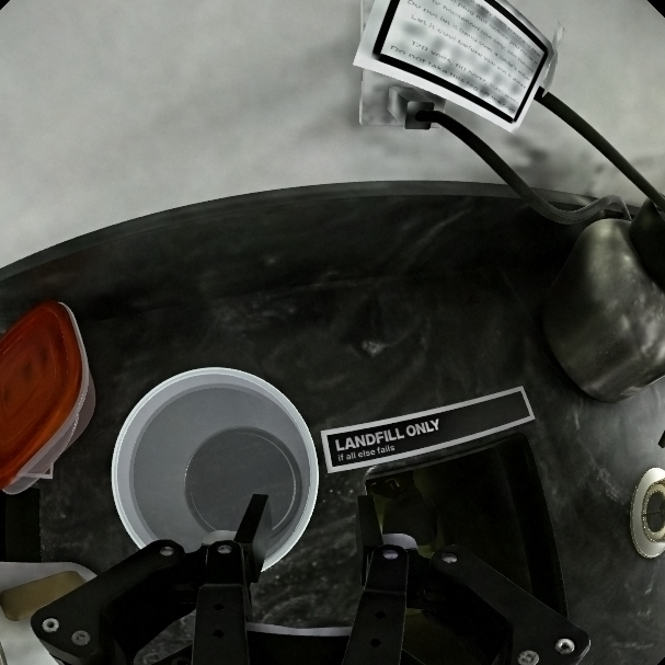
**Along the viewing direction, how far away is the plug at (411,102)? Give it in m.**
0.149

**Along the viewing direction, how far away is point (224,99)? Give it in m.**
0.164

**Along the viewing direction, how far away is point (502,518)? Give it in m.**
0.379

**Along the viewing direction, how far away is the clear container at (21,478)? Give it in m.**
0.147

